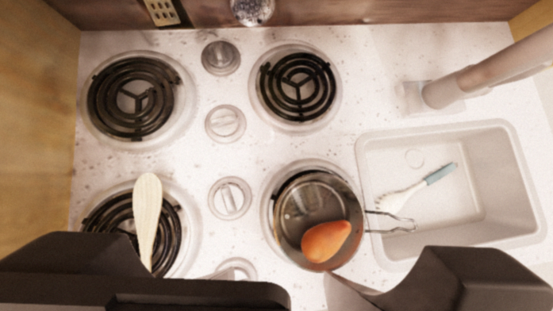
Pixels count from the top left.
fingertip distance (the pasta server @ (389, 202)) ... 24.0 centimeters.
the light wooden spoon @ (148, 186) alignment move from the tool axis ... 14.8 centimeters left / 2.4 centimeters up.
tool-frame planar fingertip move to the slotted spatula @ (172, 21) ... 13.4 centimeters left / 20.5 centimeters up.
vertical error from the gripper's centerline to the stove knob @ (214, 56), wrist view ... 16.8 centimeters up.
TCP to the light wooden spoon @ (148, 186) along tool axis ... 8.4 centimeters.
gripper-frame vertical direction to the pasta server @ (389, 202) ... Down.
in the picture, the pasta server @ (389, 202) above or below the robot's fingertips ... Above.
